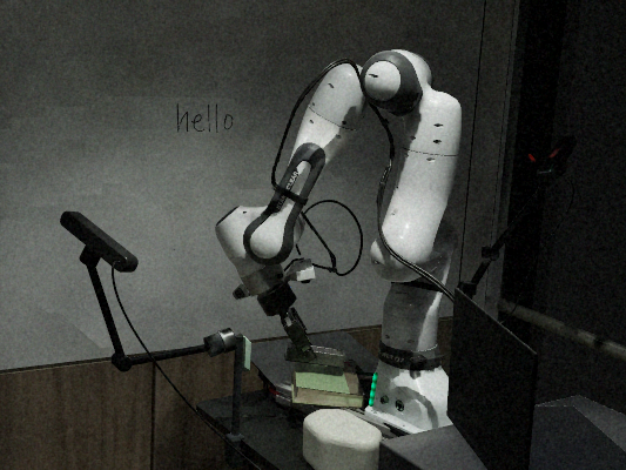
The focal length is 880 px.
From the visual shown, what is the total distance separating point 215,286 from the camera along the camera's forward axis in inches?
86.88

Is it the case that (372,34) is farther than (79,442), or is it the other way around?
(372,34)

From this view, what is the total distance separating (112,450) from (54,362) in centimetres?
28.4

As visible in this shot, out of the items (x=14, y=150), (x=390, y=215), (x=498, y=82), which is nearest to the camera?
(x=390, y=215)

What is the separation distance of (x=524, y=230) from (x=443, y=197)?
3.666 ft

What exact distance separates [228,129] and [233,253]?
42.9 cm

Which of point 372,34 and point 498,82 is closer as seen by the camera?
point 372,34

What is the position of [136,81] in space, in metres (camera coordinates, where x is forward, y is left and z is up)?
(2.001, 0.402, 0.349)

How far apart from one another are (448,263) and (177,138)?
730mm

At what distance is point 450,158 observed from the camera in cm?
164.6

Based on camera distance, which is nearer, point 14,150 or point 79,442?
point 14,150

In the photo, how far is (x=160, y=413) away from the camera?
86.86 inches

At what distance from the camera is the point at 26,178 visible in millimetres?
1925

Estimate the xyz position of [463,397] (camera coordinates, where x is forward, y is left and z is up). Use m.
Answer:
(1.495, -0.254, -0.274)

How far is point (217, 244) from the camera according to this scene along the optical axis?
7.173 ft

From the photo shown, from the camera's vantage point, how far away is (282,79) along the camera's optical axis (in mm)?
2179

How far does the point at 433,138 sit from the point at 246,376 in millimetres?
959

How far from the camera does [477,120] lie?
2503mm

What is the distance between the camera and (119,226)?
205.2 centimetres

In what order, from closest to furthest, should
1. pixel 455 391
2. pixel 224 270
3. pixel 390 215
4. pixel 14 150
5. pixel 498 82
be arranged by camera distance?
pixel 455 391
pixel 390 215
pixel 14 150
pixel 224 270
pixel 498 82

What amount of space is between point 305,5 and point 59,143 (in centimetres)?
69.2

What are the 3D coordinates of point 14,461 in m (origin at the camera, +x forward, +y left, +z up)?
(2.046, 0.698, -0.529)

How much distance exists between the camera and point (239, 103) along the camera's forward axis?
2136mm
